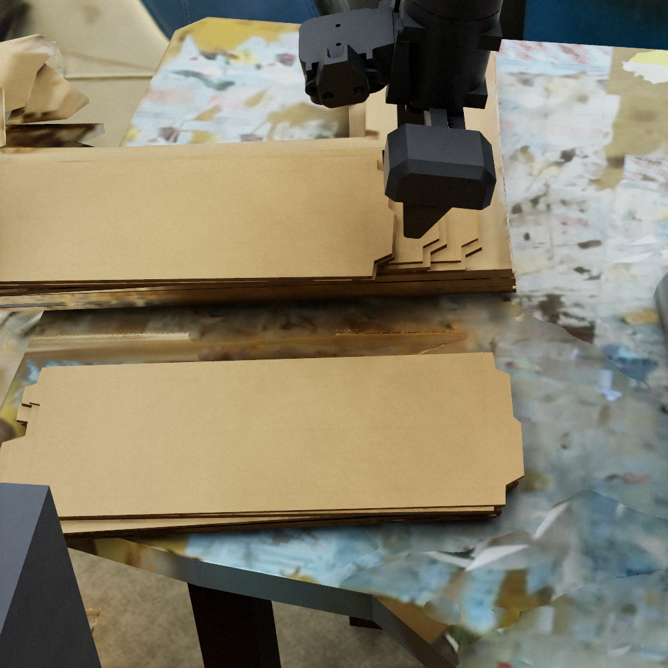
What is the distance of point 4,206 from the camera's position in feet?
3.421

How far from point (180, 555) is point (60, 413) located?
0.124 metres

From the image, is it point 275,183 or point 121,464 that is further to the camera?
point 275,183

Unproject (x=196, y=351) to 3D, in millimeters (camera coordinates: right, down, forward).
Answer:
(-89, 11, 1004)

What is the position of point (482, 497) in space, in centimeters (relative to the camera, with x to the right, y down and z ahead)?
(8.4, 9.2, 87.8)

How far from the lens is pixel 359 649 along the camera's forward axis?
1670 mm

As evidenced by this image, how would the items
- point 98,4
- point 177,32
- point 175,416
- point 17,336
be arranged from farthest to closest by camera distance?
1. point 98,4
2. point 17,336
3. point 177,32
4. point 175,416

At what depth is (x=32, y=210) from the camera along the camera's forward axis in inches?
40.86

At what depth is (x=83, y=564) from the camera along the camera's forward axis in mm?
1772

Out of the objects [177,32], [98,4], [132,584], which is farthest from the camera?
[98,4]

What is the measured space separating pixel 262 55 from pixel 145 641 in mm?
733

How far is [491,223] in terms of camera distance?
1.025m

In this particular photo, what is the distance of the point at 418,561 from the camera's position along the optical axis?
873 mm

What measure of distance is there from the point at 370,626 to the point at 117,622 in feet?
0.915

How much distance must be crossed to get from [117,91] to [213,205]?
1.452 m

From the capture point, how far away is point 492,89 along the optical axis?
1131 millimetres

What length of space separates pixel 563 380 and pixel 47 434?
1.041ft

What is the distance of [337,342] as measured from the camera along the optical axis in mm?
1002

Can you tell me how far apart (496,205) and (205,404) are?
24.5 centimetres

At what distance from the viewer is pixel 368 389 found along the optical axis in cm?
94.3

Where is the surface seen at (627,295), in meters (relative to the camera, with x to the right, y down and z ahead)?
(0.192, -0.025, 1.017)

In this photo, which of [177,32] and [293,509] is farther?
[177,32]

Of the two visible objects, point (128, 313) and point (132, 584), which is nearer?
point (128, 313)
